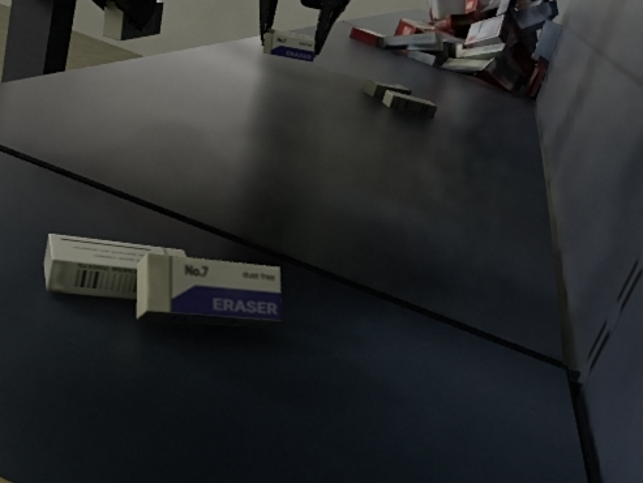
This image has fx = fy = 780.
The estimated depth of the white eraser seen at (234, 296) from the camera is 9.0 inches.
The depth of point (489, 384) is 10.0 inches.
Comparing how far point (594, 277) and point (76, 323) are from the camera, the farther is point (594, 277).
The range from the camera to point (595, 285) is 12.6 inches.
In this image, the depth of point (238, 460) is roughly 7.1 inches.
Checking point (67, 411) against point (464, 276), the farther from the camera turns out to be point (464, 276).
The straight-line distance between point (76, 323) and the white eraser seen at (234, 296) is 1.8 inches.
